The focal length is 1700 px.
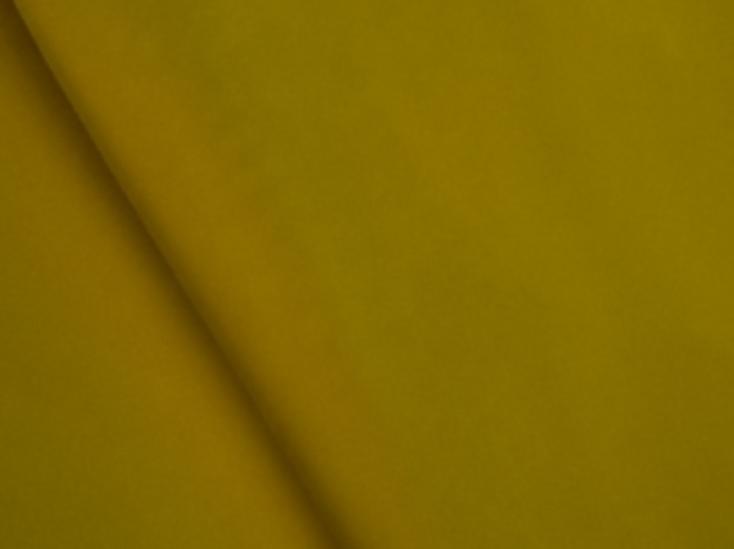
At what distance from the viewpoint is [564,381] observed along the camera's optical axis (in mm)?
61

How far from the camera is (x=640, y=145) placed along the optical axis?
60 mm

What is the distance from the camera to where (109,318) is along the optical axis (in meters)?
0.07

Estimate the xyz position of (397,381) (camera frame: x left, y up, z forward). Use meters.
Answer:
(-0.001, -0.004, 0.062)

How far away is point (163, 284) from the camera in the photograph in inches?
2.66

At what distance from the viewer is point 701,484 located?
61mm

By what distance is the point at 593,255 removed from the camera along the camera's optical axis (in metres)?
0.06

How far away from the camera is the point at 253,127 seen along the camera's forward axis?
0.200 feet

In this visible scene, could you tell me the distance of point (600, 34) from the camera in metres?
0.06

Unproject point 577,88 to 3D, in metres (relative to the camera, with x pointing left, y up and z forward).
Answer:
(-0.007, 0.007, 0.060)

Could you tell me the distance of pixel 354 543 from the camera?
0.218ft

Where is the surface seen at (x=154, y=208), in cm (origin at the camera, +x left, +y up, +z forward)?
(0.8, 0.3, 6.7)
